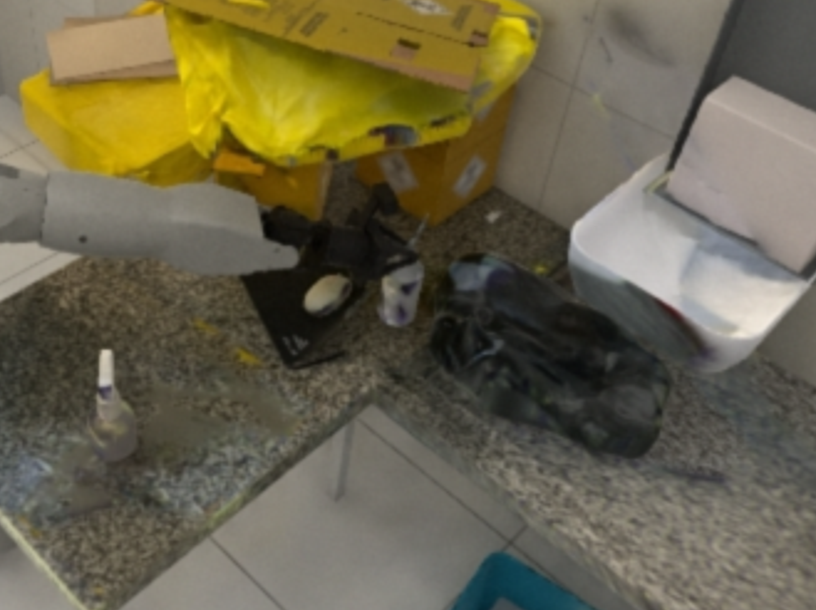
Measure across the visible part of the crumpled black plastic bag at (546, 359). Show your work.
Actual span ≈ 35.8 cm
Edges: (434, 303), (661, 417)
Span in pixels = √((661 - 434)² + (417 - 303)²) = 254 px
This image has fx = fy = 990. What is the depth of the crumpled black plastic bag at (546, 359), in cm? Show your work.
Distance from the camera = focal length · actual span / span in pixels = 990 · 35.8 / 254 = 139.5 cm
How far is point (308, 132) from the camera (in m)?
1.324
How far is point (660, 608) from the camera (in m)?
1.218
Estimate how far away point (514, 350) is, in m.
1.392
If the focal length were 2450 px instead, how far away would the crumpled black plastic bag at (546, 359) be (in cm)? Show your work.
Distance from the camera = focal length · actual span / span in pixels = 2450 · 35.8 / 254 = 345.3 cm
